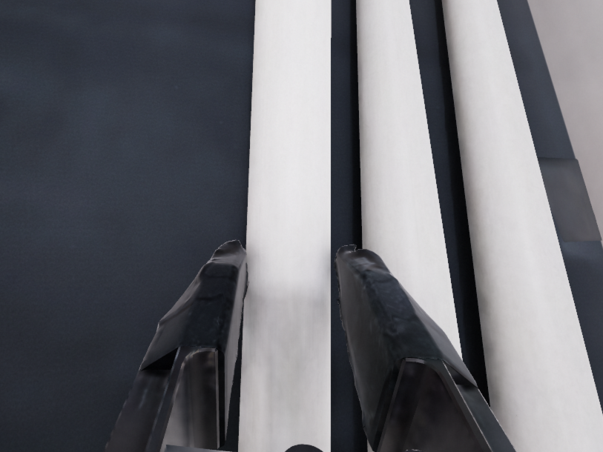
If you measured straight from the point at (130, 5) to the white table leg seen at (303, 283) with a ruler, what would you get? Answer in mm. Say it as you would aloud. One hundred ninety millimetres
Checking: how far is the white table leg seen at (303, 283) from my camera right now? Answer in mm. Say it as you would aloud. One hundred millimetres
Does the gap between the lens and the point at (231, 335) exceed 34 millimetres? True or false? True
Please report the distance between the lens and the point at (130, 5). Answer in mm. Say it as you would aloud. One hundred fifty-five millimetres
How far is the point at (389, 204) from me, looking through this camera? Answer in mm. Say it as you would aloud. One hundred forty-eight millimetres
What distance separates the point at (144, 181) from the camera? Answer in mm. Say it as you would aloud. One hundred forty-four millimetres
